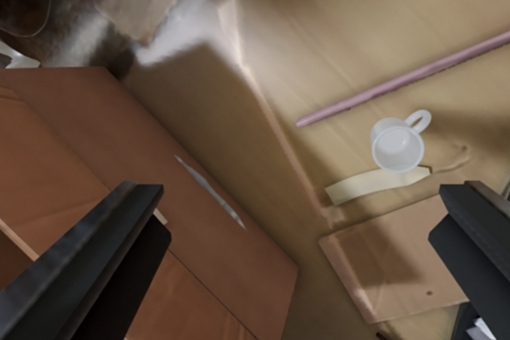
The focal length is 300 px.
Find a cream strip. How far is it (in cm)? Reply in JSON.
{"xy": [385, 180], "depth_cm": 26.2}
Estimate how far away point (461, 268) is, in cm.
7.9
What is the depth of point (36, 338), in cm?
4.5
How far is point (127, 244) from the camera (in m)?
0.067
